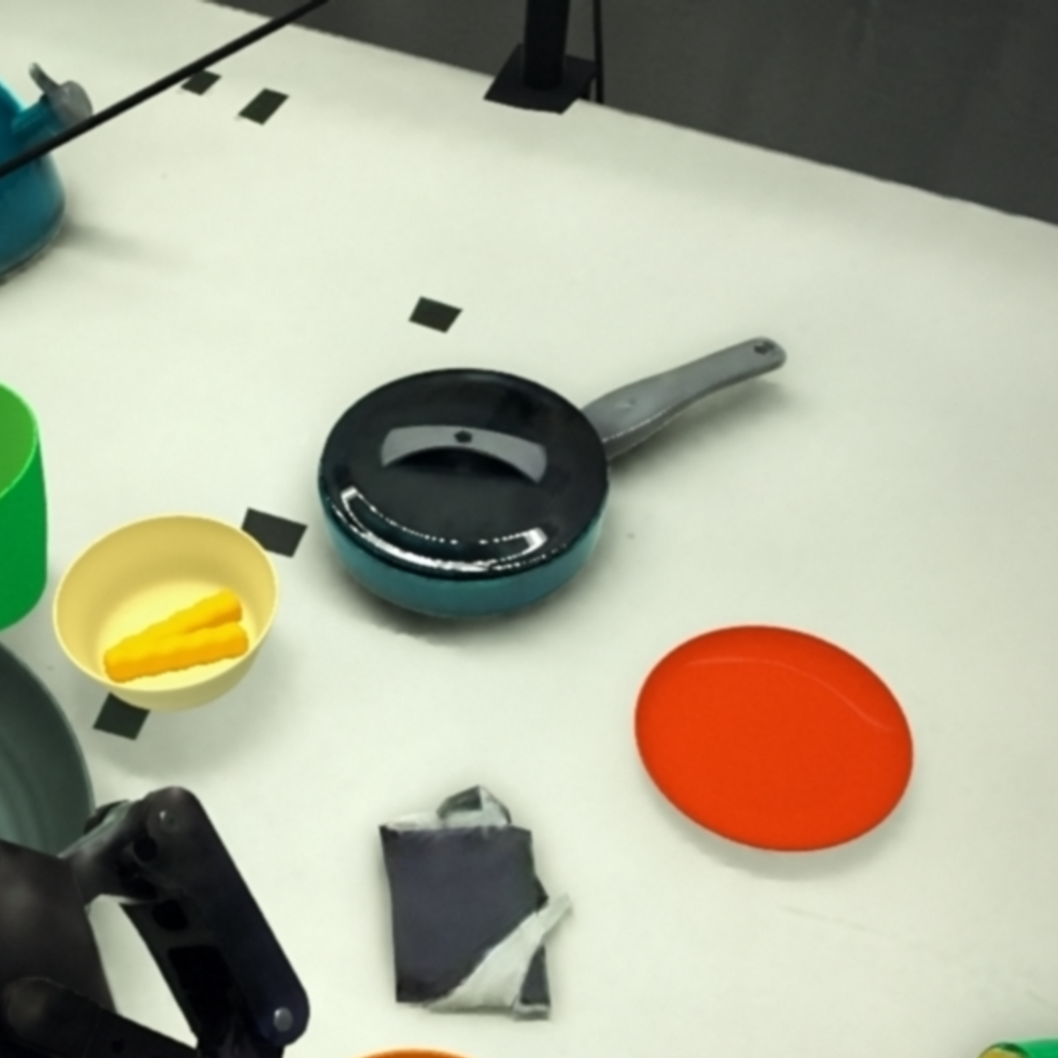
- the frying pan near [433, 506] width across (millimeters): 112
- gripper opening for the red plate near [751, 713] (millimeters): 96
- depth reading for the dark crumpled rectangle near [490, 926] (millimeters): 504
